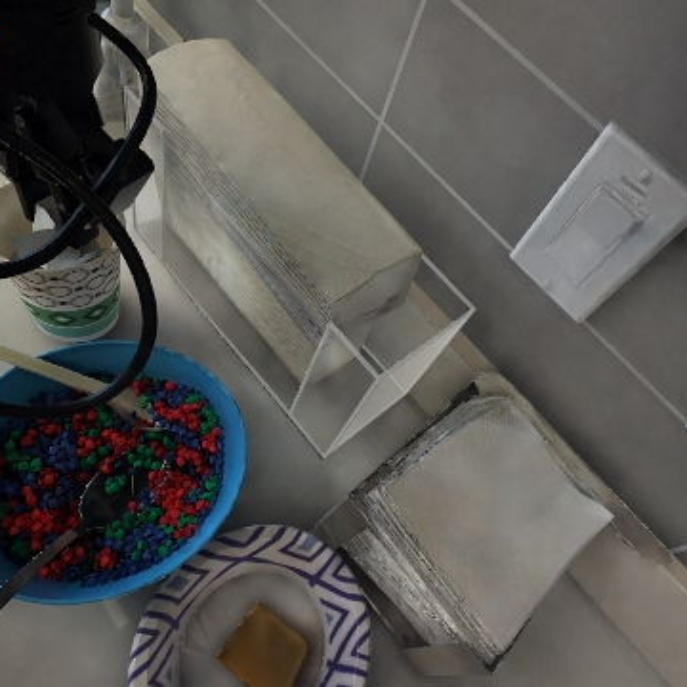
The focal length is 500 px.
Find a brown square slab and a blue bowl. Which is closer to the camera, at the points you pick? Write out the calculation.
Brown square slab: pixel (262, 642), depth ~ 34.9 cm
Blue bowl: pixel (62, 590), depth ~ 29.5 cm
Compare the depths: 29.5 < 34.9
Closer to the camera: blue bowl
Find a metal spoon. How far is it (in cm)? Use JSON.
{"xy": [102, 514], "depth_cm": 33.6}
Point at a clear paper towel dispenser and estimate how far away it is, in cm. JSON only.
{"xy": [344, 403], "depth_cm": 37.5}
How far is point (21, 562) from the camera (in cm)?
30.3
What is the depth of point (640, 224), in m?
0.290
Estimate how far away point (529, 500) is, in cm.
35.4
